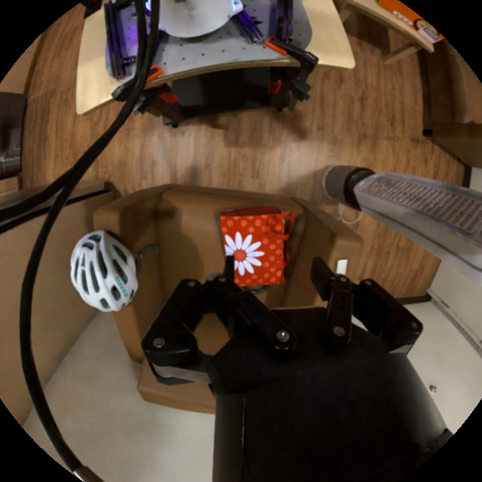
how much further does the gripper need to advance to be level with pixel (120,249)
[metres] Round it. Reply in plain English. 0.26 meters or so.
Figure out the distance from the fingertips to the white helmet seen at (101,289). [metres] Round it. Reply in plain English. I estimate 0.44 meters.
Euclidean distance, fingertips → pixel (446,230), in metres? Round it. Reply in plain English. The fingertips are 0.44 meters from pixel (446,230).
Along the approach direction, how far is pixel (106,245) past the fingertips, in metres? Round it. Reply in plain English. About 0.23 meters.
From the wrist camera, does pixel (106,245) show up left or right of the gripper? Reply in plain English. I'm going with left.
